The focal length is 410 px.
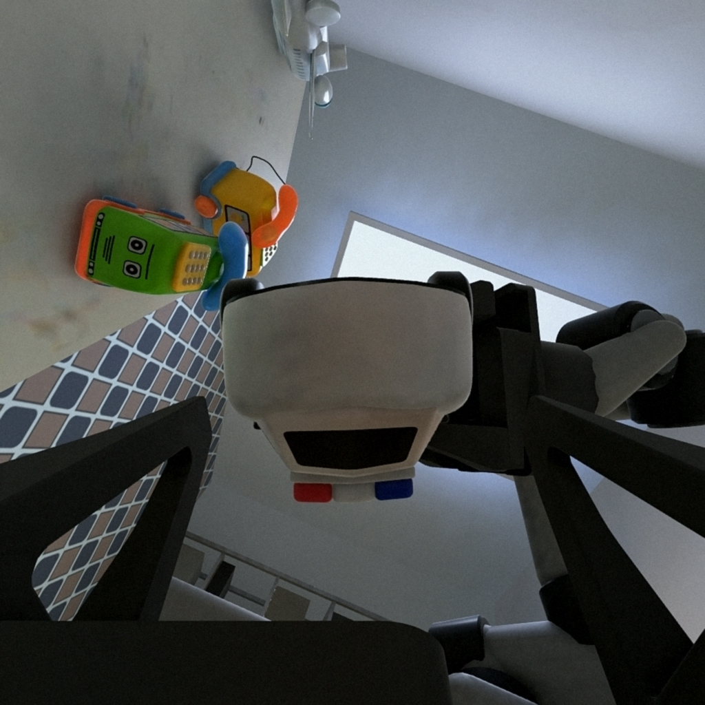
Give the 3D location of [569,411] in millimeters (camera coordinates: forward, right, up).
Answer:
(93, 50, -13)

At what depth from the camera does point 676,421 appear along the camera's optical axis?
0.271 meters

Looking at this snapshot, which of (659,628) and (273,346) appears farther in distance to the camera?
(273,346)

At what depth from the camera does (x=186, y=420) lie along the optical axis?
0.099 m

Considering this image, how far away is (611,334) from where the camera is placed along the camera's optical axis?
0.252 metres

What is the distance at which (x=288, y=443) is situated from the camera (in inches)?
4.69

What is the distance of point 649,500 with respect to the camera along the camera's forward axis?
69 millimetres

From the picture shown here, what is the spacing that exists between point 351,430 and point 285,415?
0.019m

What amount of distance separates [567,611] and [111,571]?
18.57 inches

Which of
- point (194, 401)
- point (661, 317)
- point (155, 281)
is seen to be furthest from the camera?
point (155, 281)

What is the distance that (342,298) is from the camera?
0.111 metres

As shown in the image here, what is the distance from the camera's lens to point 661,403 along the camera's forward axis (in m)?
0.276

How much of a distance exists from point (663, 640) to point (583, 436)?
0.129 ft

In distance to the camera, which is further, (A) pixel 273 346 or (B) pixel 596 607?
(A) pixel 273 346

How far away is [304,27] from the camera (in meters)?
0.380

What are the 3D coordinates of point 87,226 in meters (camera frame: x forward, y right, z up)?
(0.294, -0.191, 0.091)

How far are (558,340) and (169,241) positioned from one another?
0.964 feet

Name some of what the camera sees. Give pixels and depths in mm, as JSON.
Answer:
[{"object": "white toy airplane", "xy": [312, 50], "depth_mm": 421}]
